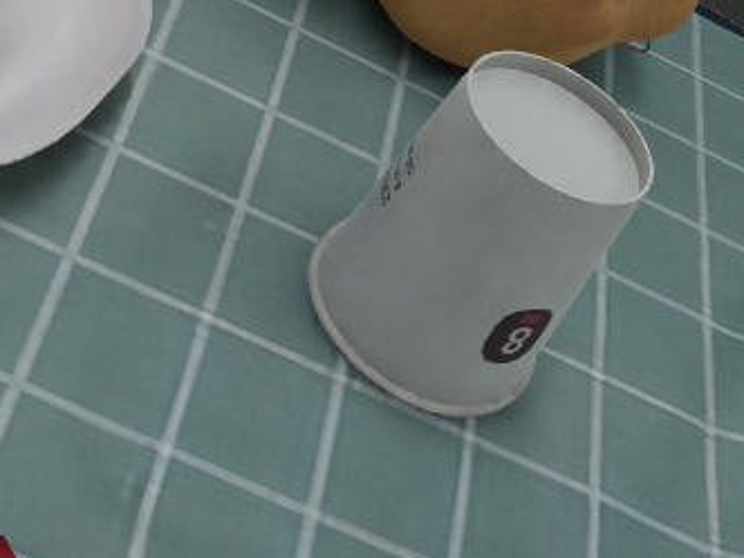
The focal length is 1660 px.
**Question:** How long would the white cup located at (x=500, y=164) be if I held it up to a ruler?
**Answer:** 3.9 in

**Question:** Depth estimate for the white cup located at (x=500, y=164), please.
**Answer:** 15.9 in

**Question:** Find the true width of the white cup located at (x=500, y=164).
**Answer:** 2.3 in

